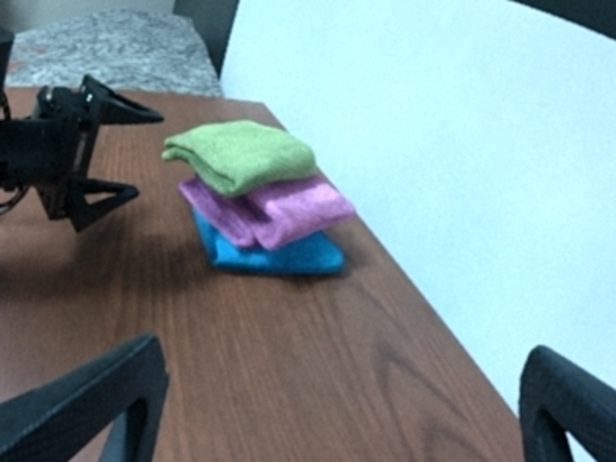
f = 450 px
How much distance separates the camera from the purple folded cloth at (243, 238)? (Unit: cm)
Around 45.3cm.
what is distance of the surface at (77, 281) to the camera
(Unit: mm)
Around 382mm.
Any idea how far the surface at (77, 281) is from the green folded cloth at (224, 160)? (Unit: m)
Just about 0.183m.
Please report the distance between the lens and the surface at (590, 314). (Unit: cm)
It's 32.7cm away.
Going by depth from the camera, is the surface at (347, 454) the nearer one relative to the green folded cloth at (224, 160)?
yep
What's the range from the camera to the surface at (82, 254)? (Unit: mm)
Roughly 414mm from the viewpoint.
